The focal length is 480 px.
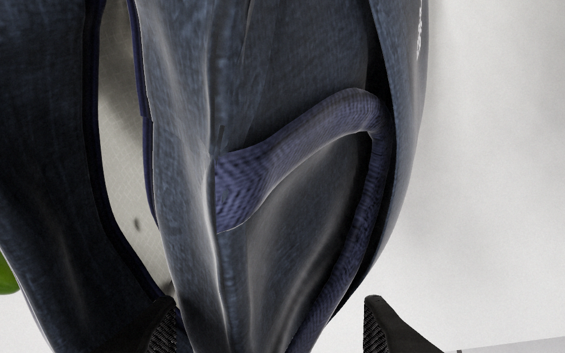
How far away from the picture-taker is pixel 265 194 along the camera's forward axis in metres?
0.11

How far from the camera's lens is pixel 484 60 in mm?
265

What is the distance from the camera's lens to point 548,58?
0.854ft

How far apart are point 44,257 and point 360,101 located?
0.11 meters

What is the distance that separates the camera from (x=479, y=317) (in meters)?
0.41

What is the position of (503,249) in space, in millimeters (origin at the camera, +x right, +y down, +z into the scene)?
(164, 54, 354)

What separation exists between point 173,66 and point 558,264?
0.35m

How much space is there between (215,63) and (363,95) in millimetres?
63

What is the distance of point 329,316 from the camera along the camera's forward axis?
195mm

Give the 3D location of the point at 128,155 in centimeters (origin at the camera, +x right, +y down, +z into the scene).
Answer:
(-8.8, -1.2, 27.2)

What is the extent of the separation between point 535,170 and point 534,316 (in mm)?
159

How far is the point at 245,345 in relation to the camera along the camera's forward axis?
0.14m

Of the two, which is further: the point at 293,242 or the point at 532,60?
the point at 532,60

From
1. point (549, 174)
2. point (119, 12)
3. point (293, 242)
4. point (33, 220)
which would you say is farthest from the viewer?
point (549, 174)

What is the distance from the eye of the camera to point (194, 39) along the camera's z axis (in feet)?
0.30

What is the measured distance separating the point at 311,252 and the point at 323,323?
36 millimetres

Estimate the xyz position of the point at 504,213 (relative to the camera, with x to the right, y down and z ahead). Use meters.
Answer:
(0.155, 0.026, 0.332)

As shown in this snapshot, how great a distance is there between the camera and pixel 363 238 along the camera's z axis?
0.19 m

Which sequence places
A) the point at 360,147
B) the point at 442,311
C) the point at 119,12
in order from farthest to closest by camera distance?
1. the point at 442,311
2. the point at 119,12
3. the point at 360,147

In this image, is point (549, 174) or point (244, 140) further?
point (549, 174)

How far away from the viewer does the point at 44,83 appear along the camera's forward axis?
13.2 cm

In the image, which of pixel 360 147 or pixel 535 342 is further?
pixel 535 342

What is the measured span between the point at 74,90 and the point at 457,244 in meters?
0.30
